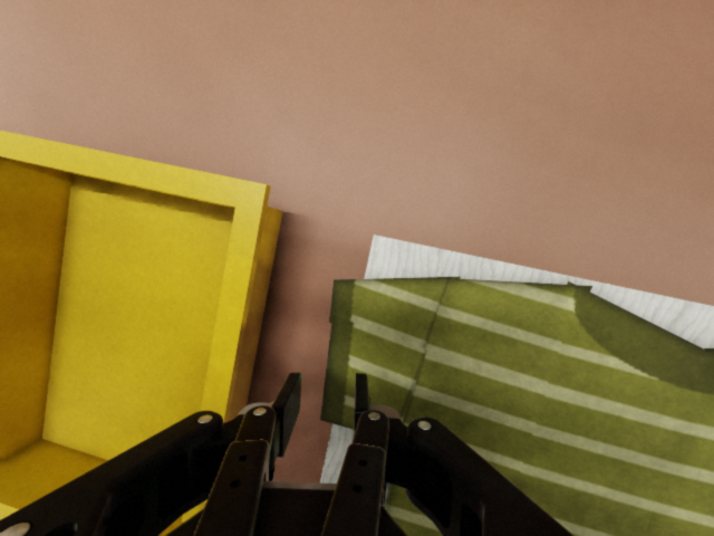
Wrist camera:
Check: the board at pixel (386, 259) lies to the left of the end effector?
Nope.
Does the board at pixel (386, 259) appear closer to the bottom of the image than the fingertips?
Nope.
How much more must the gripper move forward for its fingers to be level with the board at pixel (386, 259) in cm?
Approx. 3.3 centimeters.
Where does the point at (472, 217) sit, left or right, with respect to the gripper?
Right.
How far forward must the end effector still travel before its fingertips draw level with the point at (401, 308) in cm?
Approx. 2.7 centimeters.
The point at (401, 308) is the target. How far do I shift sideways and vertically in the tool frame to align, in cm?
4.4 centimeters to the right, 4.0 centimeters up.
